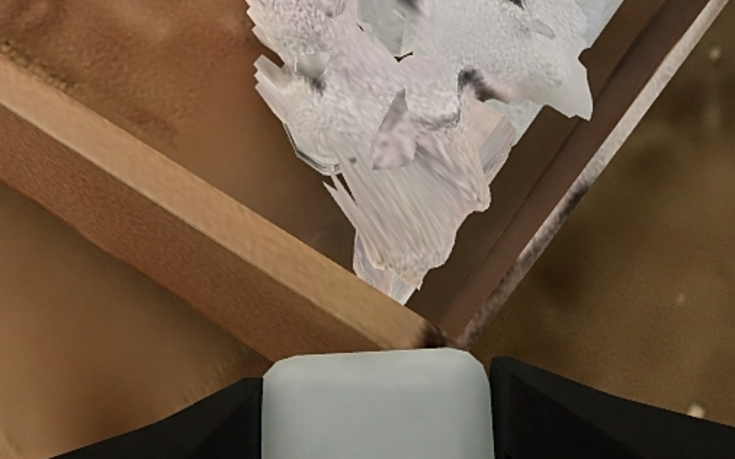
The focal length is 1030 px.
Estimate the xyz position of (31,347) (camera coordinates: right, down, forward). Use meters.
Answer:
(-0.077, 0.027, 0.236)

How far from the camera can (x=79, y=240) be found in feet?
0.804

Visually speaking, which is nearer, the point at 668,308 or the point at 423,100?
the point at 423,100

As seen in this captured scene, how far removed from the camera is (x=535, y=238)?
0.169 meters

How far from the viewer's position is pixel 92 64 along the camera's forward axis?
0.258 m

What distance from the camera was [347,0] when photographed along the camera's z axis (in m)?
0.262

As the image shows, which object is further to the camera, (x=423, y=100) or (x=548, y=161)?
(x=548, y=161)

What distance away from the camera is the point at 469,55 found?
0.214 m

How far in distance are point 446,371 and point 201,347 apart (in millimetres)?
118

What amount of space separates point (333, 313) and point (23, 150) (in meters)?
0.085

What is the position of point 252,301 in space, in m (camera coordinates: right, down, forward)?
(-0.023, 0.014, 0.202)

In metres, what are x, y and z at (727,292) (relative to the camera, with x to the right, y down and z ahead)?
(0.085, 0.015, 0.245)

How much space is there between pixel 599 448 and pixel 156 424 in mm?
42

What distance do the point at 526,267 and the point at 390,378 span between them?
0.045 meters

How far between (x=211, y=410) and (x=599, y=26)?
0.169 meters

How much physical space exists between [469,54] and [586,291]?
0.066 metres

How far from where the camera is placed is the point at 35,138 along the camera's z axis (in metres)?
0.197

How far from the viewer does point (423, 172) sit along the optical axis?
20.4 centimetres

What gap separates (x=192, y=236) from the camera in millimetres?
188

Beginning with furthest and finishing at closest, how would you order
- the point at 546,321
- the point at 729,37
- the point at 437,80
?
the point at 729,37 > the point at 546,321 > the point at 437,80

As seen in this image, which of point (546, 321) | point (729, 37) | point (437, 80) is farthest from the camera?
point (729, 37)

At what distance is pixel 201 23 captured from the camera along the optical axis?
0.863 ft
